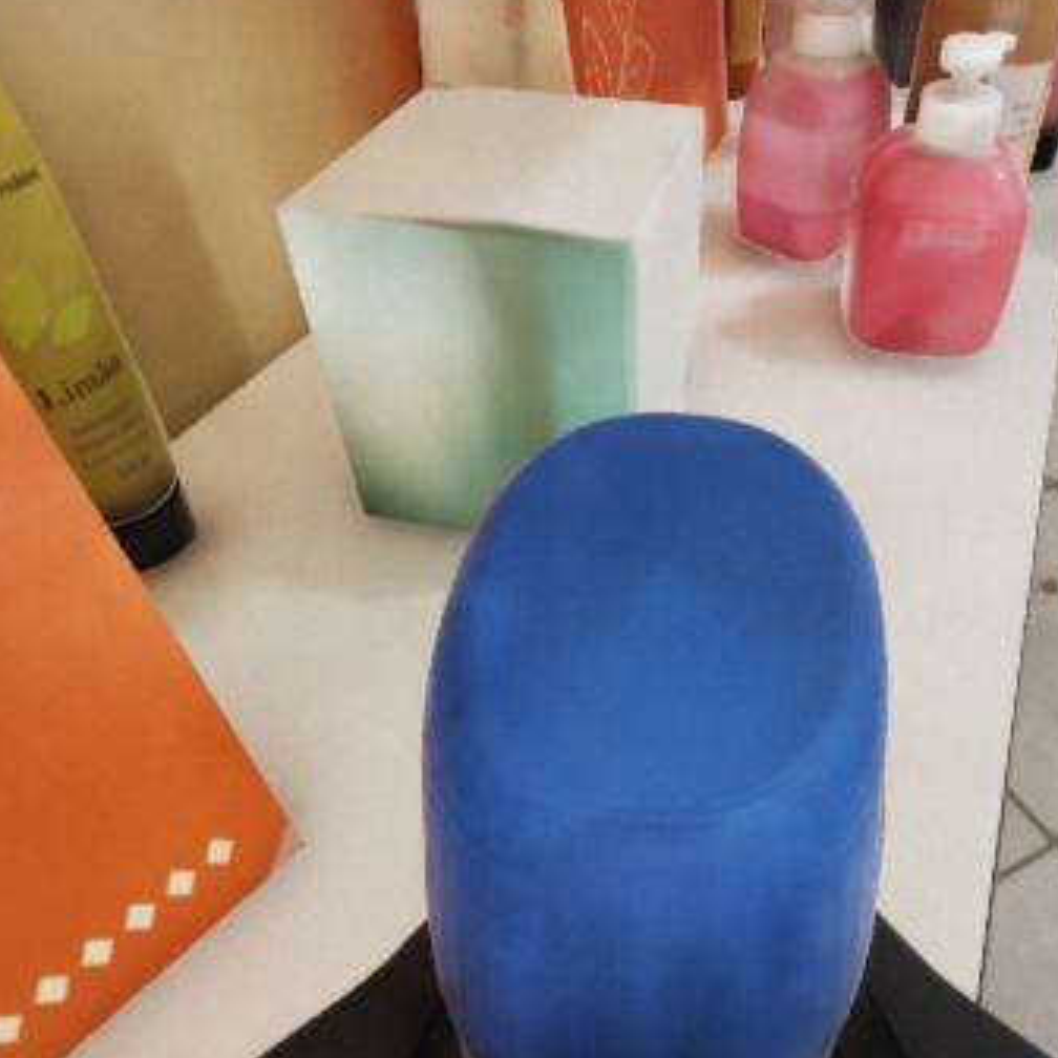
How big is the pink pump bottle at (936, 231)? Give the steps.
Real size ≈ 9.2 cm
Endpoints: (916, 355), (960, 94)
Size in the image = √((960 - 916)² + (355 - 94)²) = 265 px
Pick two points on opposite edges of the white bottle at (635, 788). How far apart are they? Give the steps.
Real size ≈ 2.9 cm
Endpoints: (422, 788), (884, 788)
Size in the image = 884 - 422 = 462 px
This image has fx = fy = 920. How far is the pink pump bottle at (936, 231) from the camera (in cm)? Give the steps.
Depth = focal length · real size / size in the image = 920 · 9.2 / 265 = 31.9 cm
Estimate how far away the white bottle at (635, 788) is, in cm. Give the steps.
Depth = focal length · real size / size in the image = 920 · 2.9 / 462 = 5.8 cm
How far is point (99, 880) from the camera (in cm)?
17.9
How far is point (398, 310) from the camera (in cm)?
24.0
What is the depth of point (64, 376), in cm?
23.7
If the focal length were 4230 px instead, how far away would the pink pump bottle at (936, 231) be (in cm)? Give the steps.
Depth = focal length · real size / size in the image = 4230 · 9.2 / 265 = 146.9 cm
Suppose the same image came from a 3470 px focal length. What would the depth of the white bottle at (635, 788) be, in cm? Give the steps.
Depth = focal length · real size / size in the image = 3470 · 2.9 / 462 = 21.8 cm
